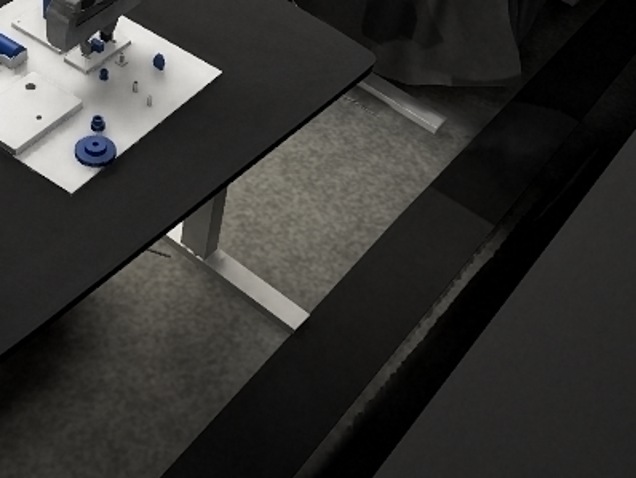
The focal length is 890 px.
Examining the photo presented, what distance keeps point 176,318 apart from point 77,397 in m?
0.31

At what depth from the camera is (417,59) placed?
256.2 centimetres

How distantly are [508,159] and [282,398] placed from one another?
1.14m

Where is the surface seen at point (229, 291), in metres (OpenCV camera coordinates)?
(-0.222, 0.131, 2.222)

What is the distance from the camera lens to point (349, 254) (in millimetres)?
2377

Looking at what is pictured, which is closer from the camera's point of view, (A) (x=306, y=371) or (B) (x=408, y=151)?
(A) (x=306, y=371)

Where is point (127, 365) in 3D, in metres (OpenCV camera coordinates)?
(-0.437, 0.289, 2.032)

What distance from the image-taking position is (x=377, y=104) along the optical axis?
2.80 m

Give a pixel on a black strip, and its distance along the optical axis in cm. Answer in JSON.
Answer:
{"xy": [400, 277], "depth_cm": 234.6}

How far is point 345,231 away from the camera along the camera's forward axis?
7.973 feet

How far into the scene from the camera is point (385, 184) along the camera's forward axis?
257.7cm

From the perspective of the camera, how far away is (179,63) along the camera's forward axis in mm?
1533

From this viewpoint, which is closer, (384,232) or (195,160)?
(195,160)

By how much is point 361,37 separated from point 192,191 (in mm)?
1418

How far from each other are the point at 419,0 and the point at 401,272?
2.461 feet

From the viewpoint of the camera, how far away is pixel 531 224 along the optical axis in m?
2.59

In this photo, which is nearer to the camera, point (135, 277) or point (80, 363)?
point (80, 363)

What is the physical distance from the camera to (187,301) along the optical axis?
2.18 metres

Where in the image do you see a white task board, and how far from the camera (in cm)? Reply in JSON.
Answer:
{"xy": [3, 101], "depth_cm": 137.3}
